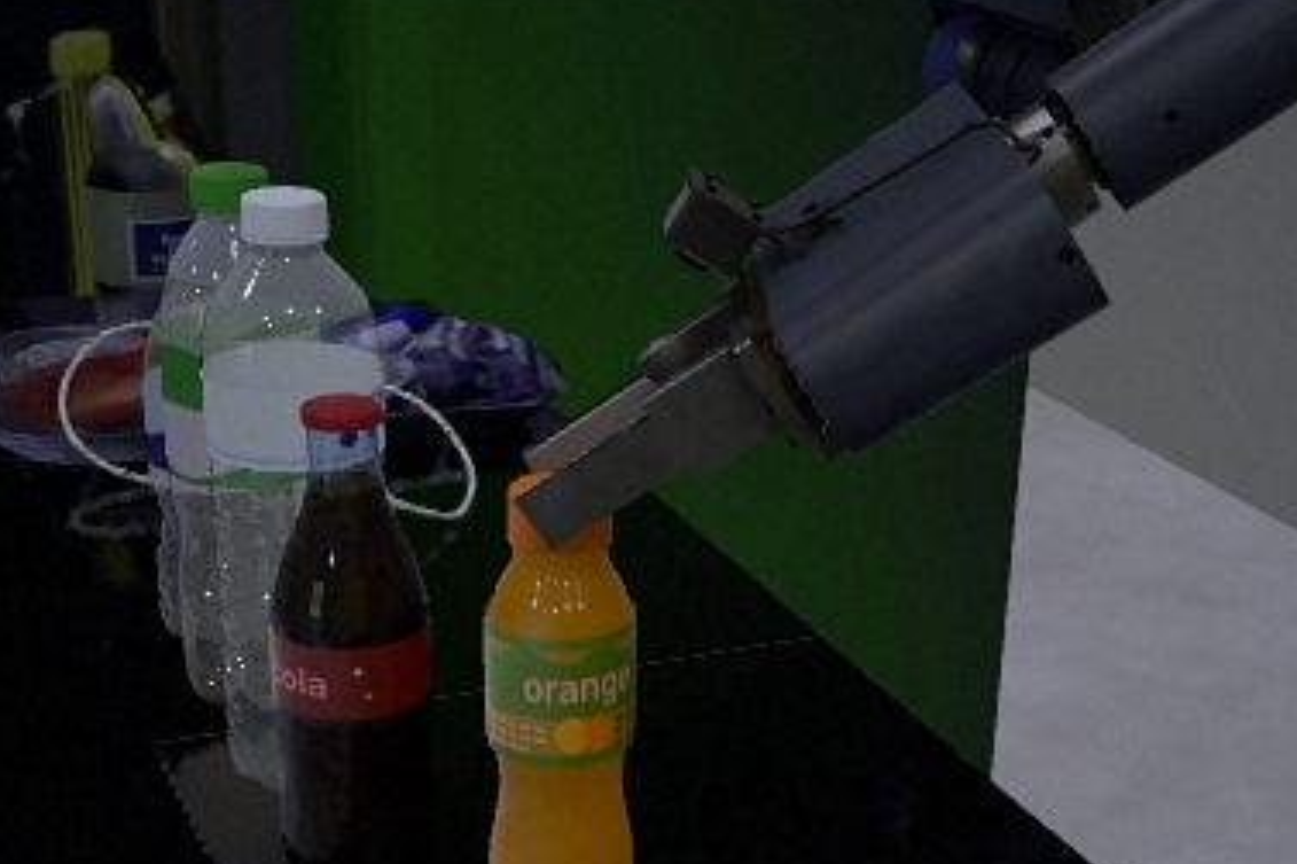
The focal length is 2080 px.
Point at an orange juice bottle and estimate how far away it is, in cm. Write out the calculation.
Pixel: (538, 686)
Edges: (495, 750), (625, 750)
Apparent size = 625 − 495 = 130 px
Physical size ≈ 4.1 cm
Depth = focal length × physical size / apparent size = 2080 × 4.1 / 130 = 65.6 cm
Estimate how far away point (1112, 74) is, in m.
0.600
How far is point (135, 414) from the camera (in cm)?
123.2
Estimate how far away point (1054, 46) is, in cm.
109.2
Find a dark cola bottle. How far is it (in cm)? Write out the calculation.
Pixel: (359, 717)
Edges: (272, 662), (432, 658)
Apparent size = √((432 − 272)² + (662 − 658)²) = 160 px
Physical size ≈ 5.6 cm
Depth = focal length × physical size / apparent size = 2080 × 5.6 / 160 = 72.8 cm
